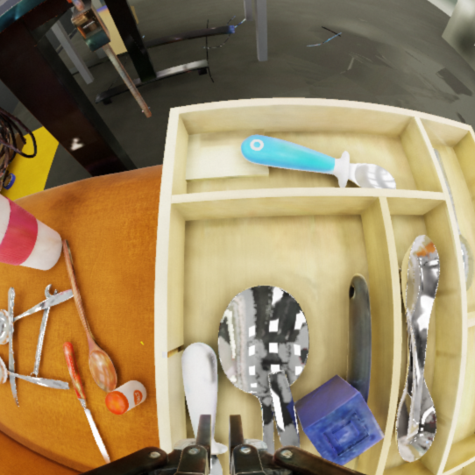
TCP centering move for the large silver spoon near (263,331) ... Right: 30 mm; up: 62 mm
left-right and up-down from the gripper's centerline to the blue handled utensil near (252,152) ... Right: 26 mm; up: 192 mm
end effector approach offset of the blue handled utensil near (252,152) ... 19 mm
TCP vertical move in camera frame for point (320,237) ... Up
the red handled utensil near (71,365) fingertip range ... 266 mm
